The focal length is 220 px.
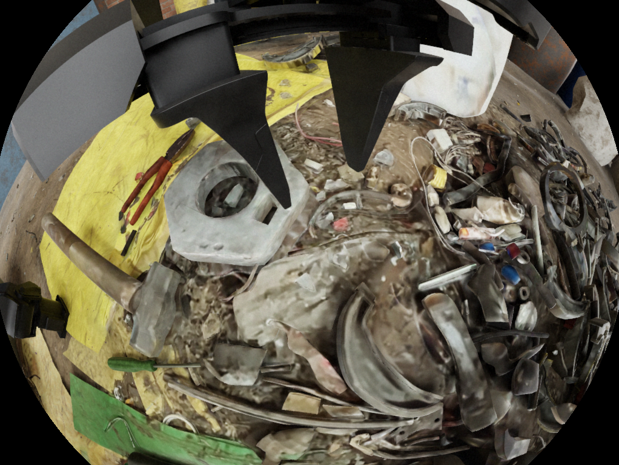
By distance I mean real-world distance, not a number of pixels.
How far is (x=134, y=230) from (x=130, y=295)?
0.14 m

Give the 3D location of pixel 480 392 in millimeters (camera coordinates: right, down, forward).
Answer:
(153, 143, 116)

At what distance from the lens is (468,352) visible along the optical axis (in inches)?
6.11

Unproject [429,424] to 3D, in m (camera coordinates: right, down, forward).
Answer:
(0.130, 0.207, 0.147)

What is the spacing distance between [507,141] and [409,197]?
281 mm

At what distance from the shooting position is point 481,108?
0.28 m

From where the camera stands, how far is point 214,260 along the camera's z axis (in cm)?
20.3

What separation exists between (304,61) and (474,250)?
466mm

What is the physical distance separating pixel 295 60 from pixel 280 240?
0.39 m

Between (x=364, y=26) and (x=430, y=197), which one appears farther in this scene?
(x=430, y=197)

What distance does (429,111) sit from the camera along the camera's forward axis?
0.30m

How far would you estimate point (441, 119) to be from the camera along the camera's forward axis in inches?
11.15

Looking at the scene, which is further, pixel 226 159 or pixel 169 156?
pixel 169 156

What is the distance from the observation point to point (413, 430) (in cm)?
14.8

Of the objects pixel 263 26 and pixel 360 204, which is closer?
pixel 263 26

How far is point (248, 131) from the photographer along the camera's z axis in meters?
0.06

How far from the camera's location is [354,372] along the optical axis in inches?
5.94
